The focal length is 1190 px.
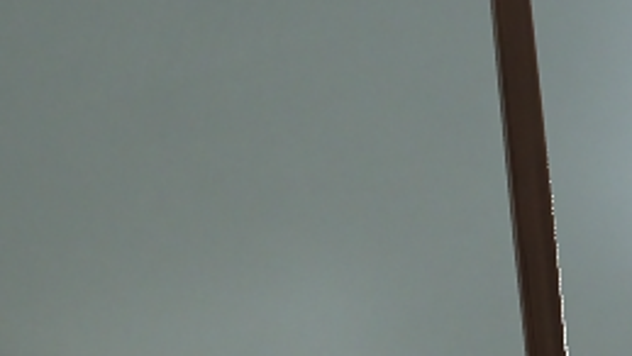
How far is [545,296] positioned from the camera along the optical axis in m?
0.206

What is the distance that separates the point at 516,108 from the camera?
0.716 ft

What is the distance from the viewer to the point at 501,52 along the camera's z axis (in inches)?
8.78

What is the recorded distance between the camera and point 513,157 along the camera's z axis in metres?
0.215

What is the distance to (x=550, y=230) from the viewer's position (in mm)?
210

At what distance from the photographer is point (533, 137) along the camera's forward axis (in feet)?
0.709

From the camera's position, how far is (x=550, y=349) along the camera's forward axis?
203 millimetres
